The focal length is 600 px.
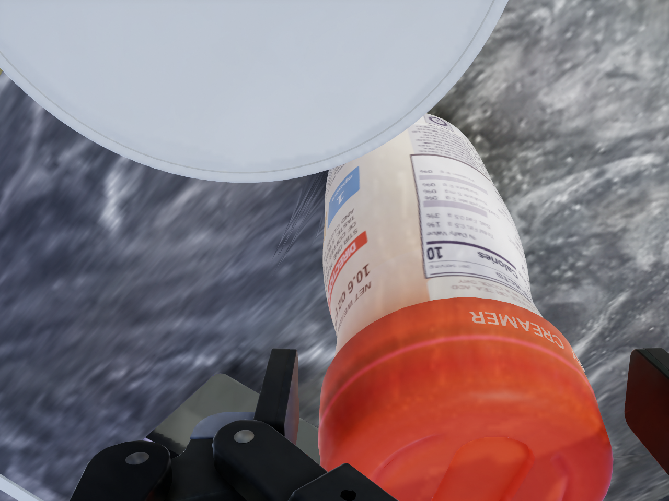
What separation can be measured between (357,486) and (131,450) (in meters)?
0.042

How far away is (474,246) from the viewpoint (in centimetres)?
18.2

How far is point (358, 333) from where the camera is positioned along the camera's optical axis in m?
0.159

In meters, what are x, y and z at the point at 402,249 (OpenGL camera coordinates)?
(0.021, 0.000, -0.183)

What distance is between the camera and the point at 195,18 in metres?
0.078

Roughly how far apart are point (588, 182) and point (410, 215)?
5.60 inches

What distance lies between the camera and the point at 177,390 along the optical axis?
37.1cm

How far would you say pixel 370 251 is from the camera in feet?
0.625

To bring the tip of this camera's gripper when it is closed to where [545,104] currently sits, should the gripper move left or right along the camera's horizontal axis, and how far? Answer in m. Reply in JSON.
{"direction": "right", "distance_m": 0.061}

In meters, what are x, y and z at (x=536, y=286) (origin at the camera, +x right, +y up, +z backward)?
(0.110, -0.020, -0.327)

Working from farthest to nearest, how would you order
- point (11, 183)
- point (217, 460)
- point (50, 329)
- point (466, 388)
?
point (50, 329), point (11, 183), point (466, 388), point (217, 460)

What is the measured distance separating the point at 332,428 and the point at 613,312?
0.246 metres

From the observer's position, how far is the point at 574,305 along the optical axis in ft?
1.095

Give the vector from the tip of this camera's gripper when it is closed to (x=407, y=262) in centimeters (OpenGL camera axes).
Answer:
(-1.2, 2.8, -0.9)

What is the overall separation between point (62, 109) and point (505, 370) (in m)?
0.101

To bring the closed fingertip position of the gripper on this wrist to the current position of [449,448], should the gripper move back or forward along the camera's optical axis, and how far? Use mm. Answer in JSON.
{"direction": "back", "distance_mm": 33}

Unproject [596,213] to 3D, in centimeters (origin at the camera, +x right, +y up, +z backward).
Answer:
(13.1, 1.9, -30.1)

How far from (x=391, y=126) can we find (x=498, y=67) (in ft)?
0.640

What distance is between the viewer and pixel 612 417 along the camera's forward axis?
0.385 meters

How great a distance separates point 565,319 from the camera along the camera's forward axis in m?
0.339

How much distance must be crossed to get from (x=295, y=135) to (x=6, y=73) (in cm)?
4.0

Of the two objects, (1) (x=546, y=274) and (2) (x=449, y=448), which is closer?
(2) (x=449, y=448)

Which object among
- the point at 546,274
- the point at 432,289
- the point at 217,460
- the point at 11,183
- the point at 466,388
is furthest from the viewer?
the point at 546,274

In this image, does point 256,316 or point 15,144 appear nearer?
point 15,144

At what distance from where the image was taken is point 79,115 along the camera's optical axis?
0.086m

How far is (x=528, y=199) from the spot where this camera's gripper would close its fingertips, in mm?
154
